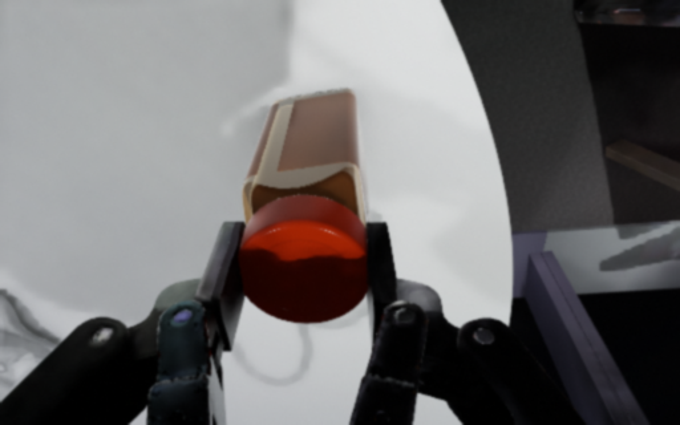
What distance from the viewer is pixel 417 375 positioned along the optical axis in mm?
100

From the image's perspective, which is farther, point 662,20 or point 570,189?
point 570,189

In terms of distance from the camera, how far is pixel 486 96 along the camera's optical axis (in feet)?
3.233

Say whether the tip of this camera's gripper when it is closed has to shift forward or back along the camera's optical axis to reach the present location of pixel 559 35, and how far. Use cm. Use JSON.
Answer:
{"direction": "forward", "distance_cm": 75.1}

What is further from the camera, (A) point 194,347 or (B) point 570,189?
(B) point 570,189

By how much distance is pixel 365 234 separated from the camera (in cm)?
14.6

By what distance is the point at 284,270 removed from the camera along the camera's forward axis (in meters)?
0.142

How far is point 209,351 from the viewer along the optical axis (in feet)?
0.346

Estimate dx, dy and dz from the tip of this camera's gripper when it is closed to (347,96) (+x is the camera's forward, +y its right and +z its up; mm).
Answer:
(49, 15, 63)

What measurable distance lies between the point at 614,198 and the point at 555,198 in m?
0.149

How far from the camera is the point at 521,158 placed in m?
1.079

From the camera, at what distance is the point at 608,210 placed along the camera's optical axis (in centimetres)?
117.2

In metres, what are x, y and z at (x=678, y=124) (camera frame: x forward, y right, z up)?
(1.026, 0.768, 0.201)

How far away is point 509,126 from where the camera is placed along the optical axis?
1.029 meters

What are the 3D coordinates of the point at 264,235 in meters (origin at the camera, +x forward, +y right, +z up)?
(0.134, -0.022, -0.007)

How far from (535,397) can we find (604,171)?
1.183 metres

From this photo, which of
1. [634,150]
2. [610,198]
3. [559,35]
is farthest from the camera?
[610,198]

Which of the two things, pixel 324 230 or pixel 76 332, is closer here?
pixel 76 332

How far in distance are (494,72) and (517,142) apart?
0.617 feet

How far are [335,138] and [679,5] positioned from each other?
0.780 m

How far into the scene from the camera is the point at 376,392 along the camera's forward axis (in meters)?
0.092

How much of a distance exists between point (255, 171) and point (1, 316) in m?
0.248

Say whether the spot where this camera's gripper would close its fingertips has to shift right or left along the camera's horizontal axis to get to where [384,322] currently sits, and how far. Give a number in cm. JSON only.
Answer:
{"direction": "right", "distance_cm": 2.3}

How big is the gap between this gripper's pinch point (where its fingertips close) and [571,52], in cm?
97.4

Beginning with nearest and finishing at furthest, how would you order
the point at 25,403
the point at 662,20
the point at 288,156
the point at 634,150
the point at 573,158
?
the point at 25,403 → the point at 288,156 → the point at 662,20 → the point at 634,150 → the point at 573,158

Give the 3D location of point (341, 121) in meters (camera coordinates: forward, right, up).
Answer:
(0.185, 0.001, 0.037)

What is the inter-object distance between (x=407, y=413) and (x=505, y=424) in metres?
0.039
